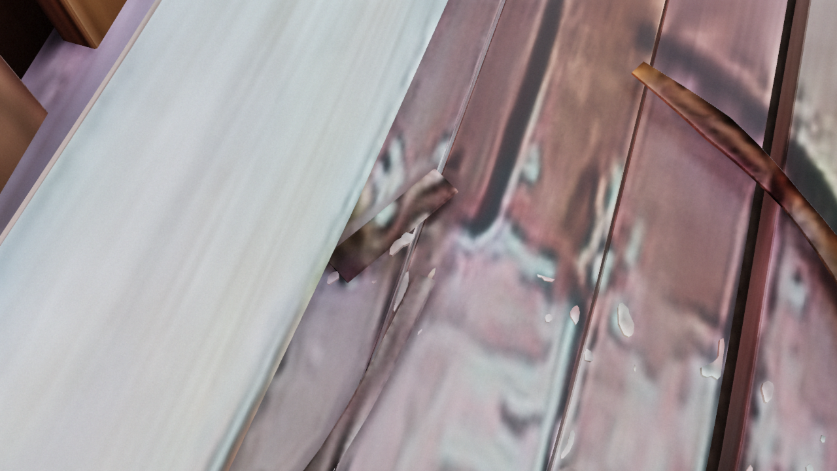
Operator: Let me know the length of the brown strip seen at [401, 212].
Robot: Around 6.9 cm
